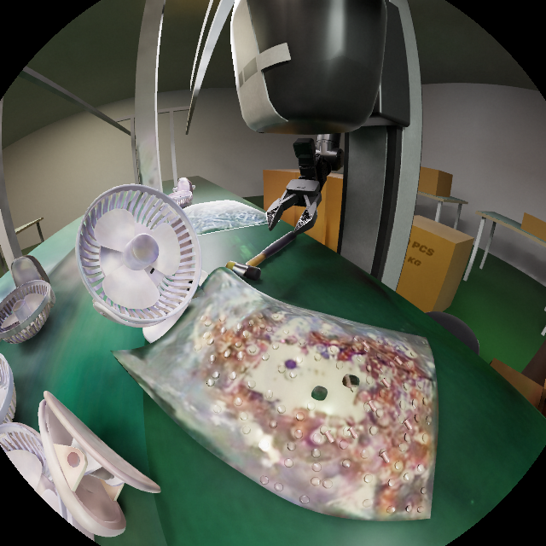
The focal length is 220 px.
nearest to cam (the point at column 315, row 501|the dark handled hammer seen at column 252, row 270): the point at column 315, row 501
Distance (the point at column 315, row 501, the dark handled hammer seen at column 252, row 270): 0.324 meters
the point at column 223, row 316 depth (from camera): 0.249 meters
larger camera distance the point at column 72, row 349 or the point at column 188, row 211: the point at column 188, row 211
